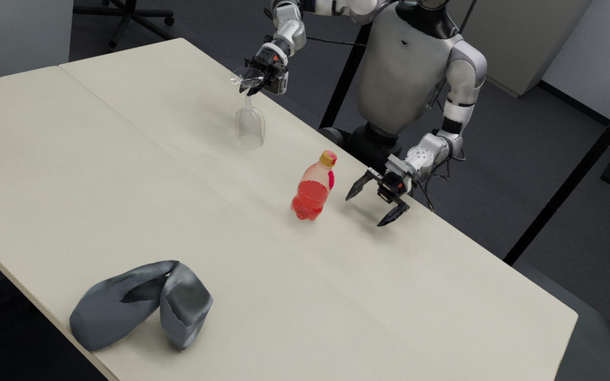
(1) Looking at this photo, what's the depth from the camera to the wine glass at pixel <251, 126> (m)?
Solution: 1.21 metres
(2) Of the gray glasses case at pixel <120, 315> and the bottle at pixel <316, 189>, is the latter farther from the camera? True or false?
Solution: True
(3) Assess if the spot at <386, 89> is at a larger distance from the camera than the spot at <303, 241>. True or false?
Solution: True
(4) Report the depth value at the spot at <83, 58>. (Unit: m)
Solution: 2.76 metres
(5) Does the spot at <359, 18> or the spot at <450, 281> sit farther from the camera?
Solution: The spot at <359, 18>
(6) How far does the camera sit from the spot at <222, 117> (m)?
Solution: 1.34 metres
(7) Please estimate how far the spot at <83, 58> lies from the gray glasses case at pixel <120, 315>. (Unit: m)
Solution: 2.29 metres
